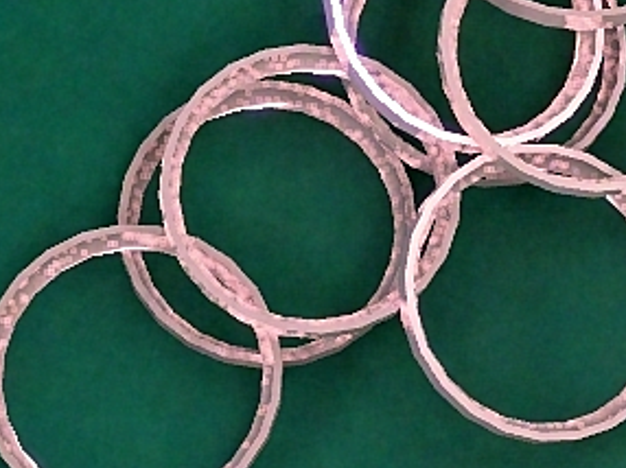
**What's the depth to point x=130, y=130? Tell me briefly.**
Looks like 43.1 cm.

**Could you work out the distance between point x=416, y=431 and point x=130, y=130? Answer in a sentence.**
The distance is about 4.5 cm.

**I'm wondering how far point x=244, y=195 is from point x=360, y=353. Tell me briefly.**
About 2.1 cm.

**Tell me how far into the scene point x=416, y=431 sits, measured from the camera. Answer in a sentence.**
The camera is 42.1 cm from point x=416, y=431.

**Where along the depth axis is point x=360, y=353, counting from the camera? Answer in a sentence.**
The camera is 42.4 cm from point x=360, y=353.

